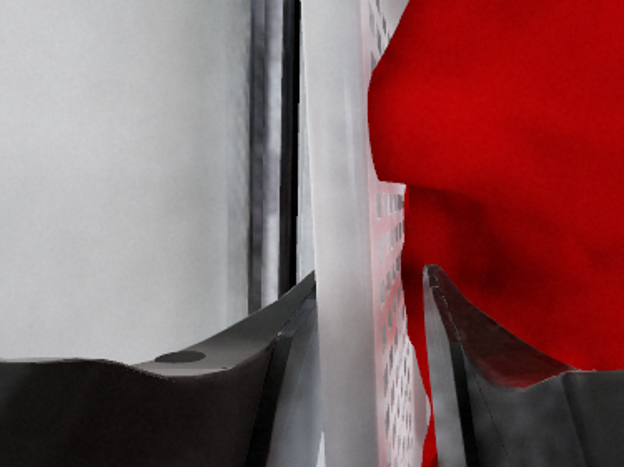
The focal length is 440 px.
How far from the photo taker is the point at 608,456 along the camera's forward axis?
27 millimetres

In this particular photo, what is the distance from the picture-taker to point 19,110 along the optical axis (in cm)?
13.4

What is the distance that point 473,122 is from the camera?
95mm

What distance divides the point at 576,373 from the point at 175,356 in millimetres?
66

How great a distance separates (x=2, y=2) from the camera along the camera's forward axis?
0.416 ft

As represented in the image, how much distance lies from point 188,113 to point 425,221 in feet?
0.437

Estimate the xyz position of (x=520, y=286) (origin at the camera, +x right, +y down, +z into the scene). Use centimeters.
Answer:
(6.4, 1.6, 11.9)

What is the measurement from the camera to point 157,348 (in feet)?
0.695

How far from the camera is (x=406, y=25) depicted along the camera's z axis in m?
0.109

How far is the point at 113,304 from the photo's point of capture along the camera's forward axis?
180mm

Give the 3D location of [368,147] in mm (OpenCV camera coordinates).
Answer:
(16, -21, 101)

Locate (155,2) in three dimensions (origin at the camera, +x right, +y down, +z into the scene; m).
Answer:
(-0.058, -0.095, 0.191)

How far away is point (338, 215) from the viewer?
0.317ft

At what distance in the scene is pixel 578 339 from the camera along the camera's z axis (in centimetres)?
11.1

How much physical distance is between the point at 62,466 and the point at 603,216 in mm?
102
